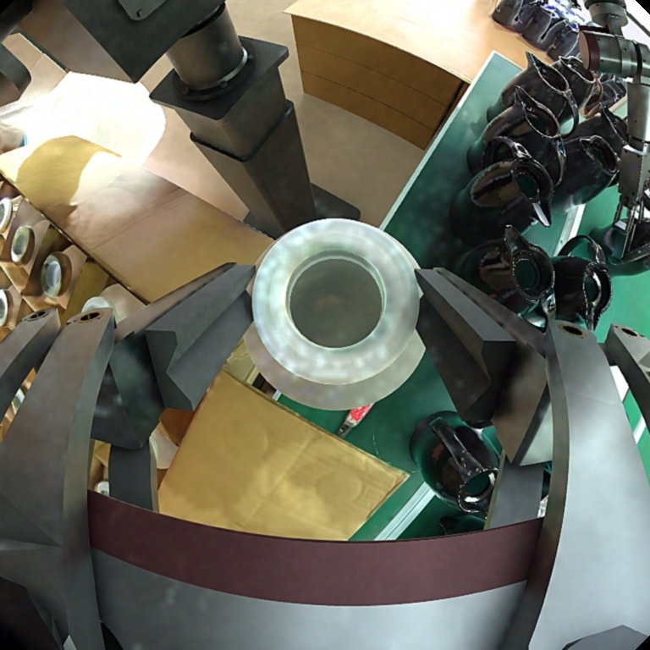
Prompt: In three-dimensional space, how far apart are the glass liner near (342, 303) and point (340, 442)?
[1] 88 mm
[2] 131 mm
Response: 2

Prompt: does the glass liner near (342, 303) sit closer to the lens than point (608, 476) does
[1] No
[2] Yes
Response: 1

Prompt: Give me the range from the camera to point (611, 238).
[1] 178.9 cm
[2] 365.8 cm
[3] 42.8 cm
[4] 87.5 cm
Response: 3

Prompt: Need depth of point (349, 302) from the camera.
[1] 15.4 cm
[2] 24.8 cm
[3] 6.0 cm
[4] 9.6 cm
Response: 2

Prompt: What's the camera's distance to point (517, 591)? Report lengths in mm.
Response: 12 mm

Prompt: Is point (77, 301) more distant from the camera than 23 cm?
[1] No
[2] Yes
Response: 2

